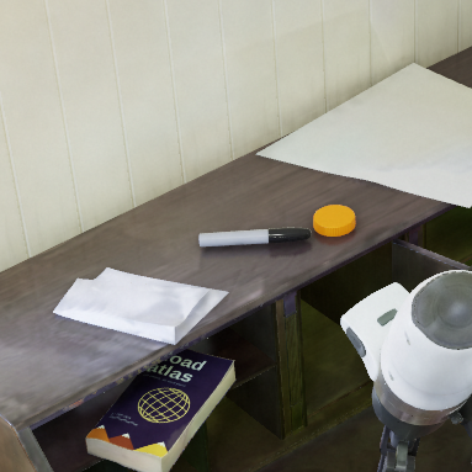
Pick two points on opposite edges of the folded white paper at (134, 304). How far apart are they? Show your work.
Real size ≈ 17.6 cm
Edge pixels: (67, 291), (202, 318)
Size in the image = √((202 − 67)² + (318 − 291)²) = 138 px
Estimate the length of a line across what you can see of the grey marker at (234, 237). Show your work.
Real size ≈ 8.6 cm
Edge pixels: (199, 240), (268, 236)
Size in the image = √((268 − 199)² + (240 − 236)²) = 69 px
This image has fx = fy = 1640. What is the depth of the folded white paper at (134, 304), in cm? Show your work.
Depth = focal length × real size / size in the image = 1640 × 17.6 / 138 = 209.2 cm
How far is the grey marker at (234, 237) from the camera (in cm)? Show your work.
Depth = focal length × real size / size in the image = 1640 × 8.6 / 69 = 204.4 cm
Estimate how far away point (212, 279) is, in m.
2.01
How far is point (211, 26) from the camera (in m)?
2.11
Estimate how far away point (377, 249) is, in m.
2.14
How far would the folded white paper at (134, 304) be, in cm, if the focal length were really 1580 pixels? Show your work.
Depth = focal length × real size / size in the image = 1580 × 17.6 / 138 = 201.5 cm
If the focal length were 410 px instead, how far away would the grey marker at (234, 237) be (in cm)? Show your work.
Depth = focal length × real size / size in the image = 410 × 8.6 / 69 = 51.1 cm
